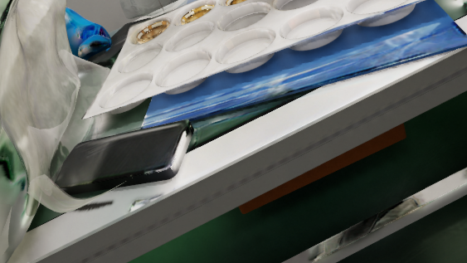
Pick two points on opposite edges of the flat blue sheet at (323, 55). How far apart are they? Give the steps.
Real size ≈ 37.3 cm
Endpoints: (149, 104), (454, 20)
Apparent size = √((454 - 149)² + (104 - 20)²) = 316 px
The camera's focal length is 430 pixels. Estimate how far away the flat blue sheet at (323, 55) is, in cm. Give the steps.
Depth = focal length · real size / apparent size = 430 · 37.3 / 316 = 50.8 cm
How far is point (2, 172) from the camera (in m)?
0.361
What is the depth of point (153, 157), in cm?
44.4
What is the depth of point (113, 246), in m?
0.425
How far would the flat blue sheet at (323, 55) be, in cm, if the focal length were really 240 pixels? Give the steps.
Depth = focal length · real size / apparent size = 240 · 37.3 / 316 = 28.3 cm
